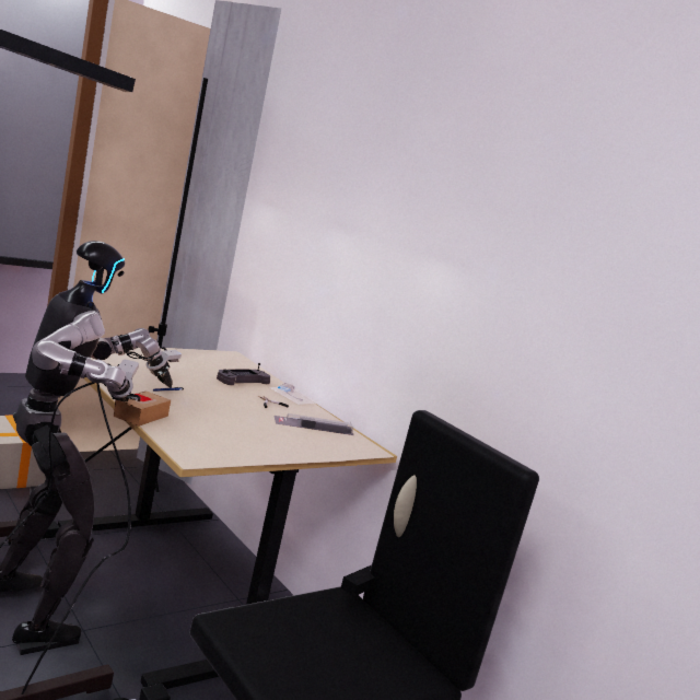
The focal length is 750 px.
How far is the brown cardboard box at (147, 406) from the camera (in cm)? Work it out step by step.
True size ~ 17.9 cm
Endpoints: (116, 417), (170, 399)
Size in the image = sqrt((170 - 116)**2 + (417 - 399)**2) = 57 px
Depth = focal length * true size / size in the image = 750 * 17.9 / 57 = 235.5 cm
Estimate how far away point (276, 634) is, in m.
1.89
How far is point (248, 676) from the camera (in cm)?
171.6
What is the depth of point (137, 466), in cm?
383.1
